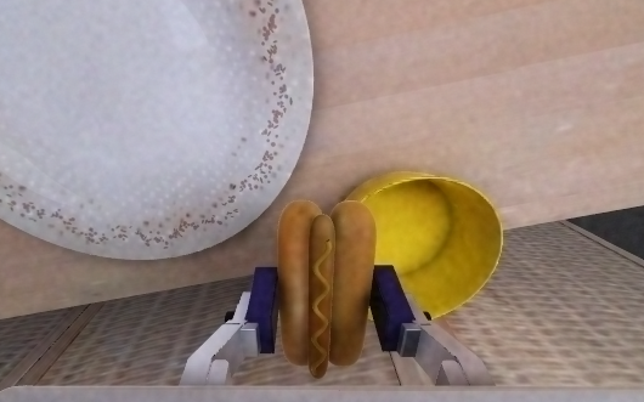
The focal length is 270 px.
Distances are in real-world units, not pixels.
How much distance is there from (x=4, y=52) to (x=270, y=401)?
0.249 meters

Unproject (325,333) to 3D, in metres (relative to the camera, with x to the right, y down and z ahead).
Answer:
(0.000, 0.061, 0.128)

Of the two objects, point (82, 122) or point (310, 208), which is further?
point (82, 122)

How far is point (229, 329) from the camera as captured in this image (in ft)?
0.328

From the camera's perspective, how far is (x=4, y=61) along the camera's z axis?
156mm

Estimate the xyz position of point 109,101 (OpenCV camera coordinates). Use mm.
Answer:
(-143, -67, 171)

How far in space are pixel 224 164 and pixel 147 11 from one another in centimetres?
10.0

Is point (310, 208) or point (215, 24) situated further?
point (215, 24)

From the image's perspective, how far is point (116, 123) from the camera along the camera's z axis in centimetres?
17.7

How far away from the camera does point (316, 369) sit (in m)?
0.137

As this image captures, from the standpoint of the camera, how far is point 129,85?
16.9 centimetres

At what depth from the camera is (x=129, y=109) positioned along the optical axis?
0.175 m

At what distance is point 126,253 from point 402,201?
0.721ft

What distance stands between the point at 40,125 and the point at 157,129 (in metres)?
0.078

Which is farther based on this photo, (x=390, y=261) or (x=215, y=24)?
(x=390, y=261)

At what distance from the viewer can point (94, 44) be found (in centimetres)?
15.8

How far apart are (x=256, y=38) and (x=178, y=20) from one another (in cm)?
5.0

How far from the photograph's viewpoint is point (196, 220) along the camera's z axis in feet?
0.655

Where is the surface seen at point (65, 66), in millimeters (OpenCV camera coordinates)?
(-164, -86, 161)

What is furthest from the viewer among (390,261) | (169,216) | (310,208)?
(390,261)

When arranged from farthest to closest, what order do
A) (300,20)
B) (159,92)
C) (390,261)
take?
1. (390,261)
2. (159,92)
3. (300,20)

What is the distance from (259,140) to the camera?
0.182 meters

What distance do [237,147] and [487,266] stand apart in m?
0.197
